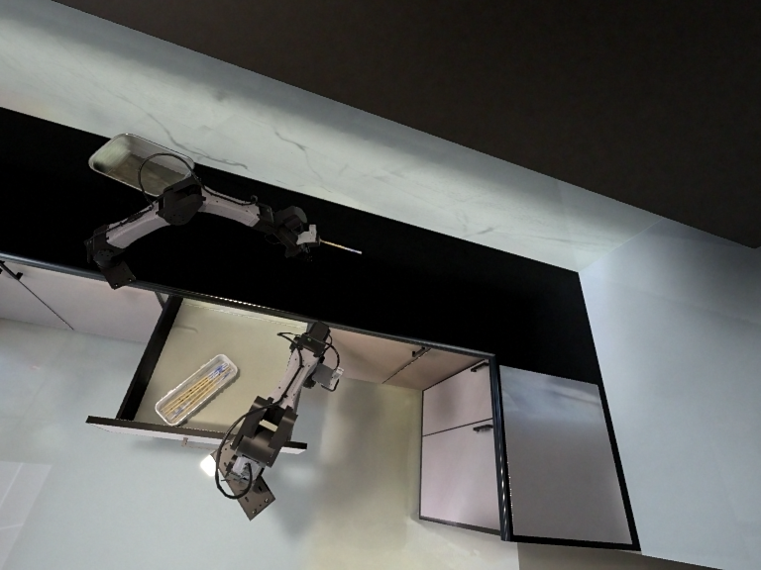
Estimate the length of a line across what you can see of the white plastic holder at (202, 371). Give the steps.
Actual span ≈ 10.4 cm
Edges: (187, 378), (206, 401)
Span in the image = √((206 − 187)² + (401 − 378)²) = 30 px
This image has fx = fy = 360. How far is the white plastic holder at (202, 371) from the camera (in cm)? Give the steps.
Depth = focal length × actual span / span in the image = 360 × 10.4 / 30 = 124.8 cm
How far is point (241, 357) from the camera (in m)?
1.36
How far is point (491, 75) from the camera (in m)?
0.78
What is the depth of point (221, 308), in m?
1.42
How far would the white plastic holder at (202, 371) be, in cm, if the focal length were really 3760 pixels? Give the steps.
Depth = focal length × actual span / span in the image = 3760 × 10.4 / 30 = 1303.5 cm
